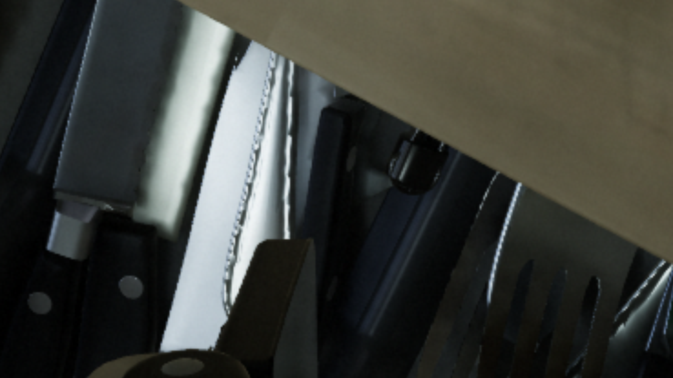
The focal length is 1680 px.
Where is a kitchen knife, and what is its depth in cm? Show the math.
Pixel: (124, 64)
Edge pixels: (55, 185), (134, 206)
Size in the image = √((134 − 55)² + (206 − 185)²) = 82 px
Real size ≈ 2.3 cm
Depth = focal length × real size / size in the image = 1680 × 2.3 / 82 = 47.1 cm
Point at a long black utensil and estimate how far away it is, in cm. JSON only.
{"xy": [329, 205], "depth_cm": 46.3}
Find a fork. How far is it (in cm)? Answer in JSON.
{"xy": [548, 251], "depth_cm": 46.6}
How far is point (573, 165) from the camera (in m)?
0.286
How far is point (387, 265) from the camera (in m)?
0.480
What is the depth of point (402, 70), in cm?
28.4
